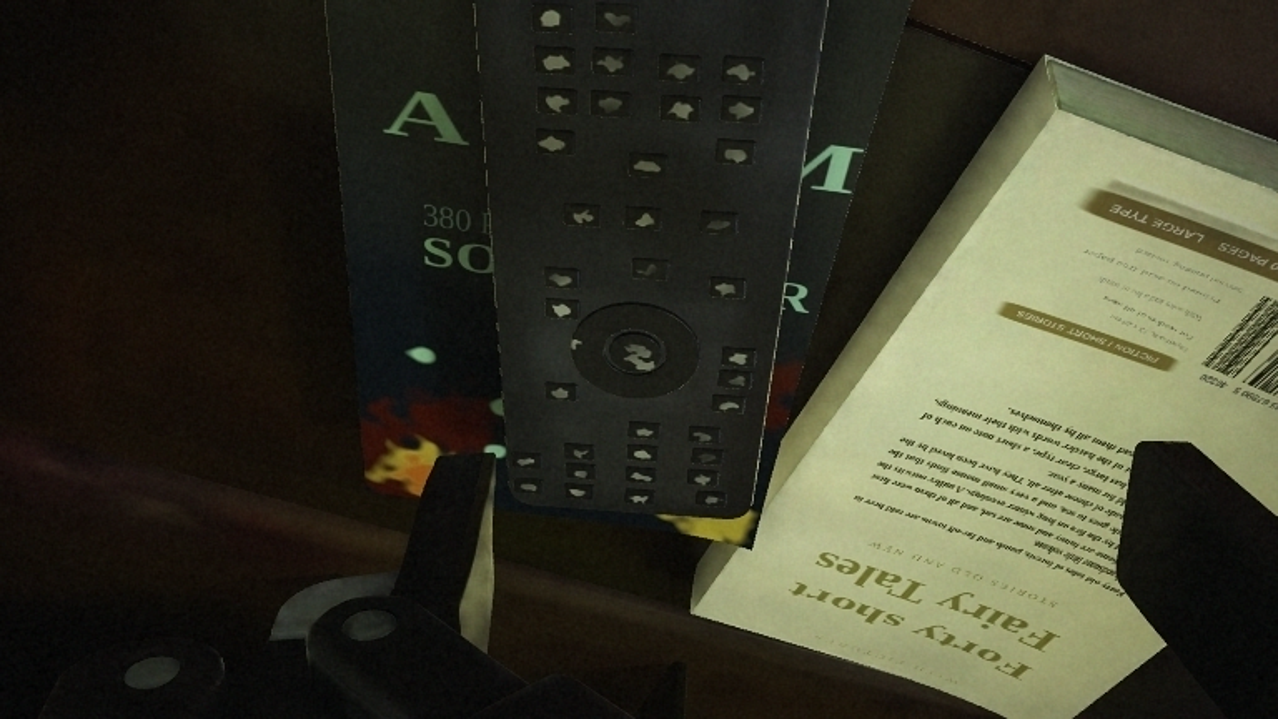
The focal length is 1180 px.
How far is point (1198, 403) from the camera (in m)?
0.284
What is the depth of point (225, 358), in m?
0.333
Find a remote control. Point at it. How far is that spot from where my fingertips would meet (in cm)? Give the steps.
Where the fingertips would meet: pixel (797, 472), depth ≈ 17.1 cm
Remote control: pixel (654, 105), depth ≈ 20.4 cm
Forward = object depth - fingertip depth = 20.4 - 17.1 = 3.3 cm
Right of the fingertips ≈ -2.0 cm
Down from the fingertips ≈ -6.0 cm
Distance = √(forward² + right² + down²) = √(3.3² + (-2.0)² + (-6.0)²) = 7.1 cm
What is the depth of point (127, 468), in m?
0.366
